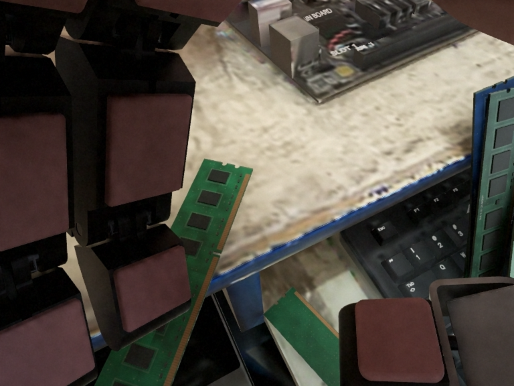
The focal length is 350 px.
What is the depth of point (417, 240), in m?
0.265
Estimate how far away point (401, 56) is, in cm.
24.9
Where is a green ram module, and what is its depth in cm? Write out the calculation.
Pixel: (300, 313)
Edges: (297, 352), (329, 324)
Span in the image = sqrt((329 - 297)^2 + (352 - 324)^2) = 43 px
True span: about 3.0 cm
Depth = focal length * true span / span in the image = 350 * 3.0 / 43 = 24.4 cm
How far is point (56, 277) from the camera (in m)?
0.094
